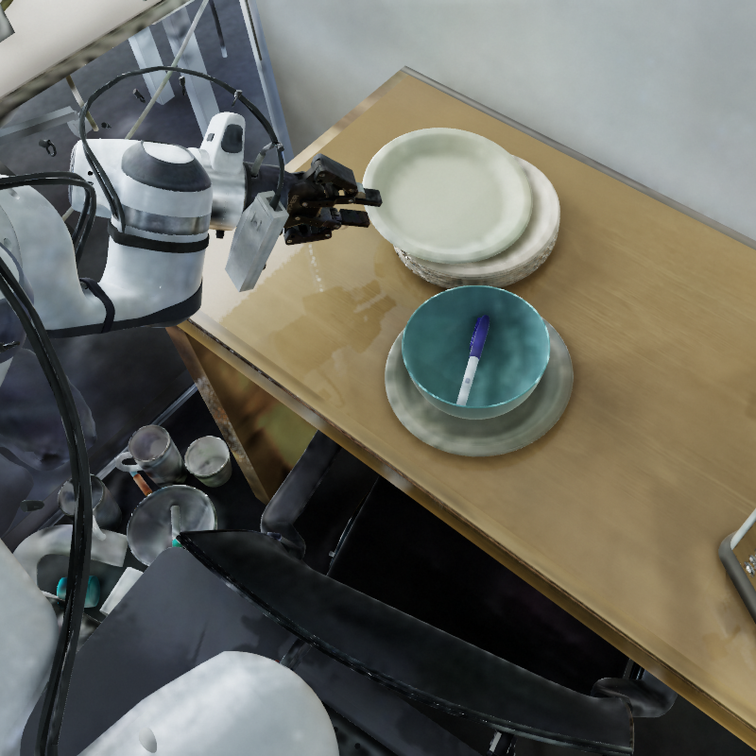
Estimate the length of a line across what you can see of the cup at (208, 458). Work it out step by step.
Actual span: about 11.1 cm
Endpoints: (192, 442), (229, 479)
Apparent span = sqrt((229 - 192)^2 + (479 - 442)^2) = 52 px
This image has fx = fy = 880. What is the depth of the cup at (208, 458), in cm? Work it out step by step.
Depth = focal length * actual span / apparent span = 880 * 11.1 / 52 = 187.8 cm
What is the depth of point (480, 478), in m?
0.996
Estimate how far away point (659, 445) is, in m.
1.006
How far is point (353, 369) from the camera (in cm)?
108.2
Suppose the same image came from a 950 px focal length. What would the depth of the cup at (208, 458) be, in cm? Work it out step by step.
Depth = focal length * actual span / apparent span = 950 * 11.1 / 52 = 202.8 cm
